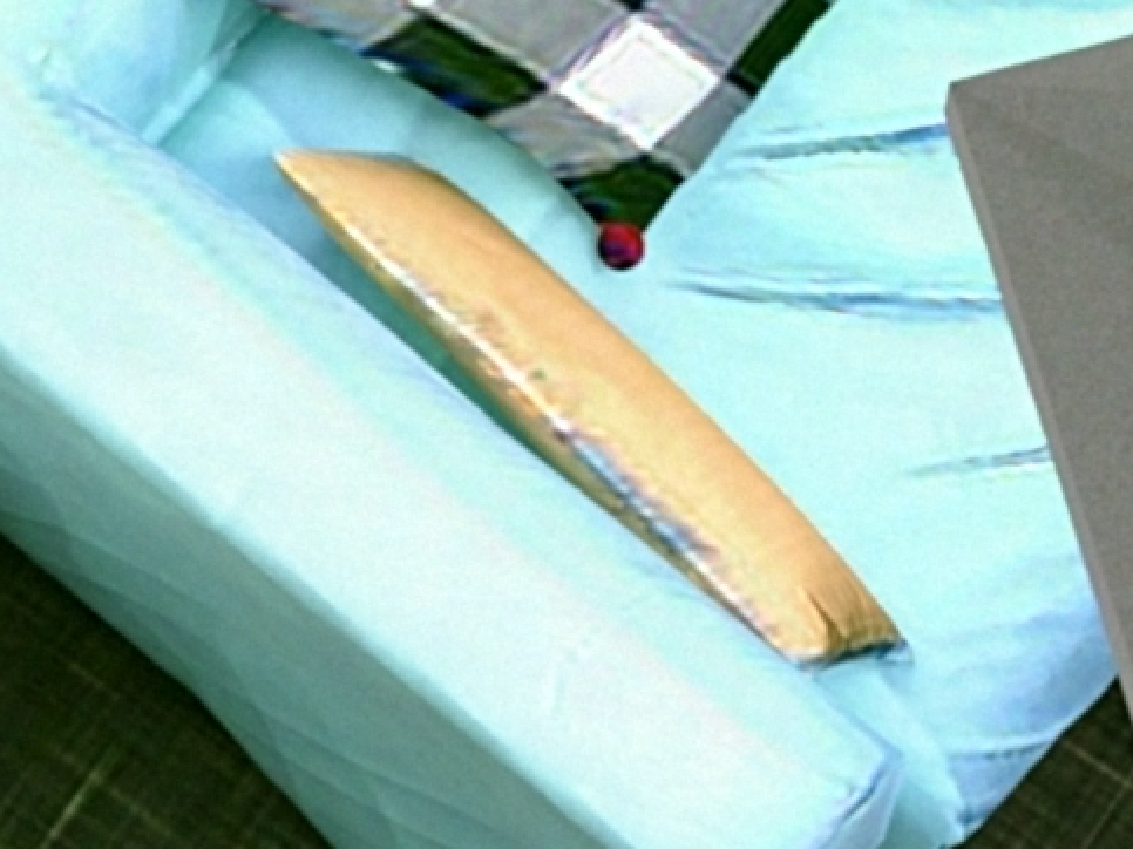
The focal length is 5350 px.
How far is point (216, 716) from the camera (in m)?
4.042
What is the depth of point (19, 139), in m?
3.543
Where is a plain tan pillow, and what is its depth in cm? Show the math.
Pixel: (568, 345)
Opposite edges: (341, 150), (852, 661)
Apparent size = √((852 − 341)² + (661 − 150)²) = 723 px
True size ≈ 49.9 cm
Depth = focal length × true size ÷ apparent size = 5350 × 49.9 ÷ 723 = 369.2 cm
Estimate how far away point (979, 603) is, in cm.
368.8
